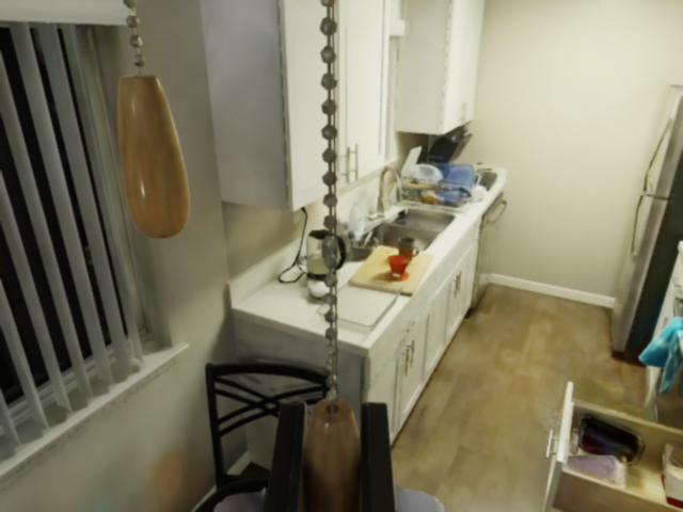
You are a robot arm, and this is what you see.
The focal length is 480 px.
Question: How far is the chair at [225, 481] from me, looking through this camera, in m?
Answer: 1.81 m

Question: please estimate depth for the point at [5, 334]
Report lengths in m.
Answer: 1.30 m

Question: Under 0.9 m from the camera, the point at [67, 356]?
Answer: no

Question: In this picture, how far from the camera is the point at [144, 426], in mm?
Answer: 1720 mm

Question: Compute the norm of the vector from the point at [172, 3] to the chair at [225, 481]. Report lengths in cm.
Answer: 166 cm

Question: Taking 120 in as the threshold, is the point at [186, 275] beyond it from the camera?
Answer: no

